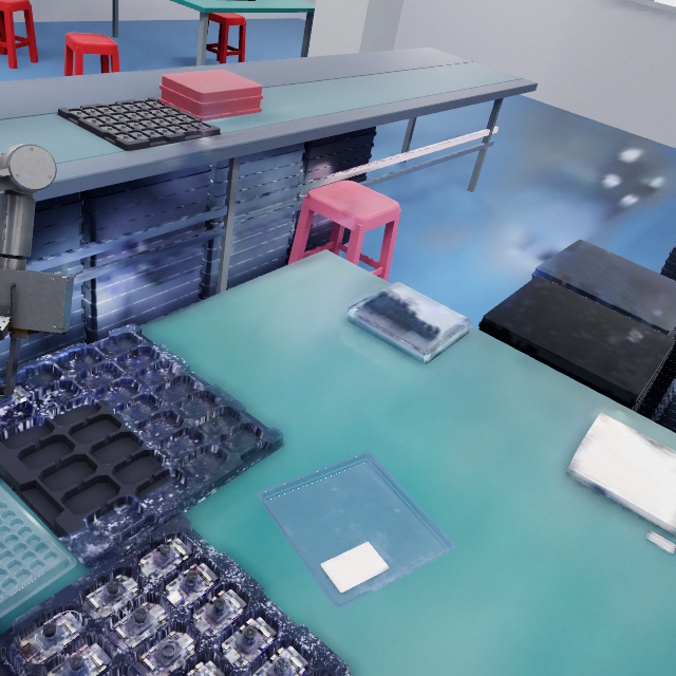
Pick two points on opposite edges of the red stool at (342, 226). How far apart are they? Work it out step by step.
Real size ≈ 44.2 cm
Opposite edges: (299, 218), (395, 236)
Size in pixels = sqrt((395 - 299)^2 + (236 - 218)^2) = 98 px
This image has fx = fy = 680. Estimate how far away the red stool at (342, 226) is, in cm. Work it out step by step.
Depth = focal length * real size / size in pixels = 680 * 44.2 / 98 = 306.7 cm
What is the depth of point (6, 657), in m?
0.754
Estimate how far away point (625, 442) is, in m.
1.277
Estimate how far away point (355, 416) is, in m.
1.216
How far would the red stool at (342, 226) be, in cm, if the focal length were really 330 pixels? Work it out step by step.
Depth = focal length * real size / size in pixels = 330 * 44.2 / 98 = 148.8 cm
